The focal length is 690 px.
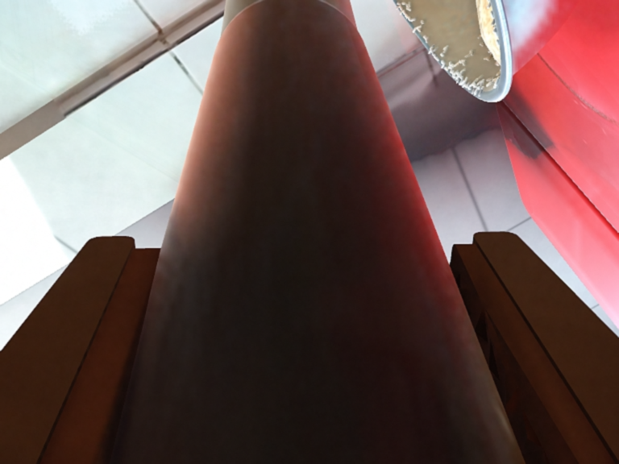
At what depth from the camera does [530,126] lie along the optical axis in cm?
98.2

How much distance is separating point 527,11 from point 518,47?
0.101 feet

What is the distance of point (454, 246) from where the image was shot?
0.215 ft

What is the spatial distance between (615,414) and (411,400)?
14mm

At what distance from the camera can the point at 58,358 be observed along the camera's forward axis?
4.7 centimetres

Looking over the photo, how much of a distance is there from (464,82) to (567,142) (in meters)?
0.323

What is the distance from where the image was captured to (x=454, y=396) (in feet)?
0.133

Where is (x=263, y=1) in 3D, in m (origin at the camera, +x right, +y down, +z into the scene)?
(-0.006, -0.032, 0.096)

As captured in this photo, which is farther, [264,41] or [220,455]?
[264,41]

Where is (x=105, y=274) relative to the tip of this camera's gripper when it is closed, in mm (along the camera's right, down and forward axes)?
(-17, -3, -10)

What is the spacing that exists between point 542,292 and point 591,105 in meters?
0.726

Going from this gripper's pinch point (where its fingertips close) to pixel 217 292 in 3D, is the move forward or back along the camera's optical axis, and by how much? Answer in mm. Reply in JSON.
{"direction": "back", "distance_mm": 22}

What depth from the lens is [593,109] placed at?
715 mm

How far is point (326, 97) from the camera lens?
0.227 feet

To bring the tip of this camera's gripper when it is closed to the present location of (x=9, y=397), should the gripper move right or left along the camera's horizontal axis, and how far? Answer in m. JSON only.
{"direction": "left", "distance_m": 0.018}

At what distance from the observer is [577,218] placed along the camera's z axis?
101.4 cm

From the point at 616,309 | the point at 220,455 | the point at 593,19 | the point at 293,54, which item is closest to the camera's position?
the point at 220,455

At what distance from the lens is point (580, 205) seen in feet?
3.175

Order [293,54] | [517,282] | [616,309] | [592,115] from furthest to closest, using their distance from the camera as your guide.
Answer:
[616,309], [592,115], [293,54], [517,282]

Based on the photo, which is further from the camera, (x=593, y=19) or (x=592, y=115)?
(x=592, y=115)

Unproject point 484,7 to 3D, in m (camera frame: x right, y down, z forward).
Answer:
(0.138, -0.177, 0.545)

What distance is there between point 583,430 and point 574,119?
81.1cm

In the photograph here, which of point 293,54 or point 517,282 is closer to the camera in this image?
point 517,282

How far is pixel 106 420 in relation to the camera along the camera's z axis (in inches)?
1.64

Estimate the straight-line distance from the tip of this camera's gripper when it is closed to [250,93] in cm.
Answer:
2.2

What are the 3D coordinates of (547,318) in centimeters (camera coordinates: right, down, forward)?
(1.8, 0.7, 5.2)
